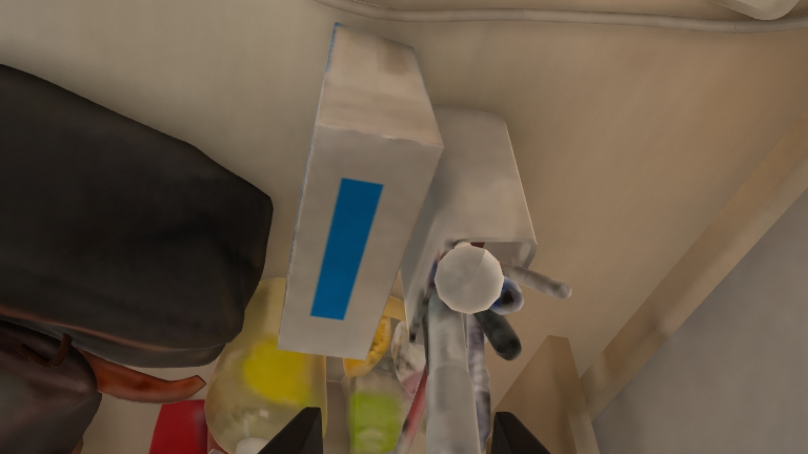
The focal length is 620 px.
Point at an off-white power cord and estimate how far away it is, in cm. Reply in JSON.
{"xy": [712, 24], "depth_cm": 30.7}
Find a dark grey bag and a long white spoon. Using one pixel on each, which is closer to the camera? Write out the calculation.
Dark grey bag: pixel (115, 239), depth: about 29.0 cm
Long white spoon: pixel (483, 281), depth: about 14.6 cm
Depths: 14.6 < 29.0
Answer: long white spoon
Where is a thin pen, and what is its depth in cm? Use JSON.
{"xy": [554, 291], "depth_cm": 24.6}
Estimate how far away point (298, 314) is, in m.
0.312
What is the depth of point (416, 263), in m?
0.310
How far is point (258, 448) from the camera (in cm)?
35.2
